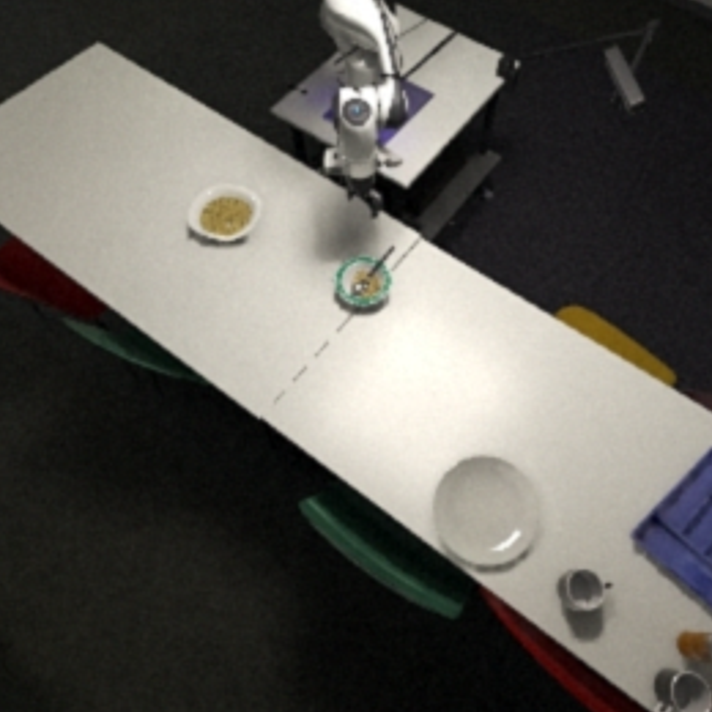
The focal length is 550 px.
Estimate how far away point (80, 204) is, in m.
1.750
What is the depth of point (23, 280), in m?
1.947
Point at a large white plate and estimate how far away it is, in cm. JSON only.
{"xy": [466, 502], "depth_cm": 138.2}
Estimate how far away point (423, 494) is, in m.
1.393
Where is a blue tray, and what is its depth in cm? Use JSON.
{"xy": [702, 538], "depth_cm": 137.3}
